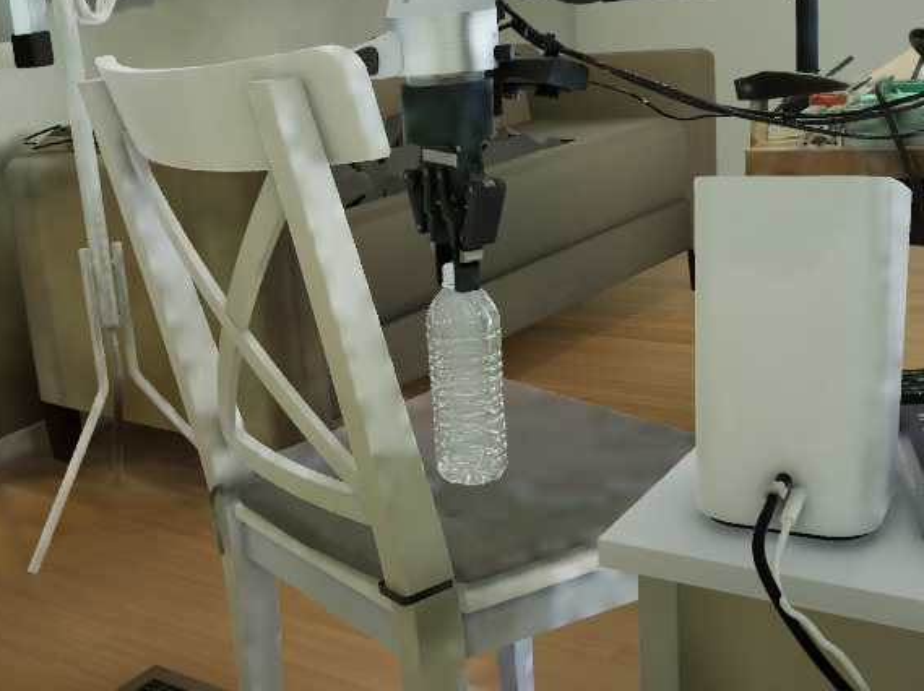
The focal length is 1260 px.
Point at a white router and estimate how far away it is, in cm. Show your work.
Location: (817, 352)
Endpoints: (803, 177), (803, 536)
Size in pixels = 536 - 177 = 359 px
True size ≈ 20.6 cm
Depth = focal length * true size / size in pixels = 1260 * 20.6 / 359 = 72.3 cm
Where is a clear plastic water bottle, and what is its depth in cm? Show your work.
Location: (474, 398)
Endpoints: (461, 293), (472, 484)
Size in pixels = sqrt((472 - 461)^2 + (484 - 293)^2) = 191 px
True size ≈ 16.8 cm
Depth = focal length * true size / size in pixels = 1260 * 16.8 / 191 = 110.8 cm
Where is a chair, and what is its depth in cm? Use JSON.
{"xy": [143, 119], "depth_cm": 108.4}
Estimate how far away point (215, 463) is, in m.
1.303
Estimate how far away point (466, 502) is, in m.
1.192
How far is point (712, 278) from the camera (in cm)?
71.0
